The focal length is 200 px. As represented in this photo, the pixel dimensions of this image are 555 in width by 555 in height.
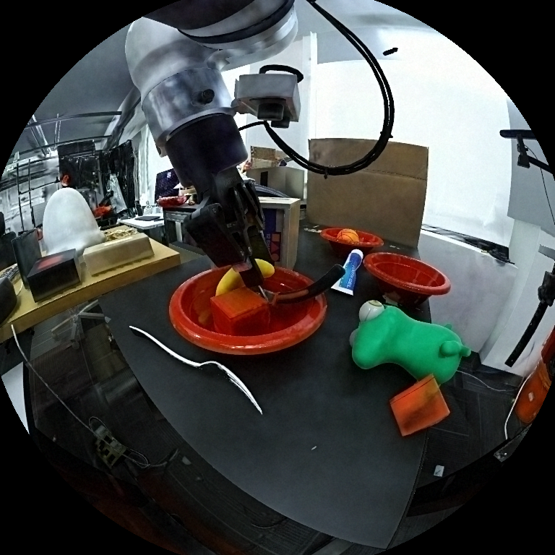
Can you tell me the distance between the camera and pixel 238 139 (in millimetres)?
152

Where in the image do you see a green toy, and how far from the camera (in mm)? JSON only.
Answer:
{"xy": [397, 329], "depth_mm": 160}

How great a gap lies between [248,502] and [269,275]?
82.9cm

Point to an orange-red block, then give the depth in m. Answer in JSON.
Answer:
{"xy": [426, 401], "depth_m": 0.110}

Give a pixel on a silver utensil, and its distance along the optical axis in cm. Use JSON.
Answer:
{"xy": [215, 369], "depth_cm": 17.0}

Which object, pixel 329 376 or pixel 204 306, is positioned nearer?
pixel 329 376

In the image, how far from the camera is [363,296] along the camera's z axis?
0.322 meters

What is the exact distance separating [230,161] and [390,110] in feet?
0.551

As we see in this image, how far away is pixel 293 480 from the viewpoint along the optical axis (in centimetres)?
8.8

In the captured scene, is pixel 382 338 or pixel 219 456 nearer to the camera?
pixel 219 456

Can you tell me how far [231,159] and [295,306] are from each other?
0.181m

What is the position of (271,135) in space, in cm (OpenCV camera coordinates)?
(-0.8, -18.2, 21.6)

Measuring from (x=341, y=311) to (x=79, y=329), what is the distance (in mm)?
1910

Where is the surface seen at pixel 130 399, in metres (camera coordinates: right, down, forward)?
(-0.754, 0.624, 0.711)

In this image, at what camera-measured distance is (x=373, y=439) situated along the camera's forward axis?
112 mm

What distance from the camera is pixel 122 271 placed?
322 millimetres

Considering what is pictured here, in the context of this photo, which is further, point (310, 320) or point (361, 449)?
point (310, 320)

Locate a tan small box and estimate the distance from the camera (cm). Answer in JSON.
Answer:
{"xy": [92, 256], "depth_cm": 28.6}

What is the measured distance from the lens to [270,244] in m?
0.325

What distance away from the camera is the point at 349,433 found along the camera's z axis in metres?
0.121

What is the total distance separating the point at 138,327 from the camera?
0.222 meters

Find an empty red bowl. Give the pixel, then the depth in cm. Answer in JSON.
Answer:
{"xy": [412, 273], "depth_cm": 36.1}
